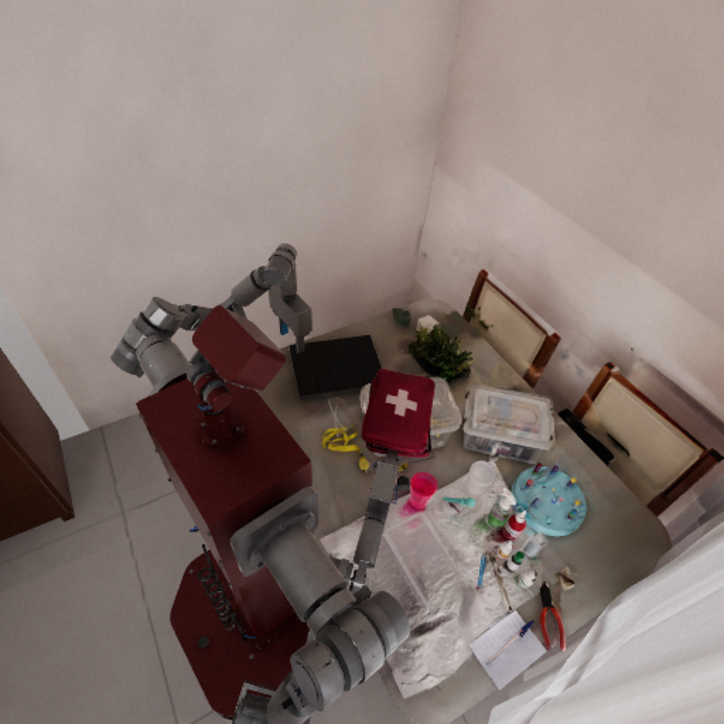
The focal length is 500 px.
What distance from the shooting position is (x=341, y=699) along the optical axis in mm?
1613

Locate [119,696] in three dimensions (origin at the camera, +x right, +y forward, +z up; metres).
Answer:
(-0.773, 1.581, -1.065)

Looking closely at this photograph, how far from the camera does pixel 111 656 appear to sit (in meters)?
1.651

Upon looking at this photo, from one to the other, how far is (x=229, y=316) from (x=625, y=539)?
112.6cm

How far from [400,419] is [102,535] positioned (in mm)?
1455

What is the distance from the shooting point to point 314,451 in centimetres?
134.9

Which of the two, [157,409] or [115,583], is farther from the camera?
[115,583]

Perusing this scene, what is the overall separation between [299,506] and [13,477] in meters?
1.344

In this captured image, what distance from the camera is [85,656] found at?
64.83 inches

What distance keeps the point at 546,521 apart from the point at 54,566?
1.738 m

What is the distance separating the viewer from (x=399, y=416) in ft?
3.681

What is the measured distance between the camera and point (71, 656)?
164.4cm

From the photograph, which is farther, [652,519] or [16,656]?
[16,656]

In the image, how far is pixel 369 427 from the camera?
3.631 feet

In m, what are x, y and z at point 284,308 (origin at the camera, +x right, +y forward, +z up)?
(-0.200, 1.290, 0.138)

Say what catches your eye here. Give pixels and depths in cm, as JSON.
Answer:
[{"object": "black slab", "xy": [314, 368], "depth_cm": 152.2}, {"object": "green plant", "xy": [431, 359], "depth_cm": 151.2}, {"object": "red handled pliers", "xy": [545, 597], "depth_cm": 112.1}, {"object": "clear tray", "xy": [427, 567], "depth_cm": 115.7}]

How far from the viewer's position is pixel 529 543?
1164 millimetres

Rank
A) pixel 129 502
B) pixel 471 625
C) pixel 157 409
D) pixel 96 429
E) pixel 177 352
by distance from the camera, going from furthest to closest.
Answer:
pixel 96 429
pixel 129 502
pixel 471 625
pixel 177 352
pixel 157 409
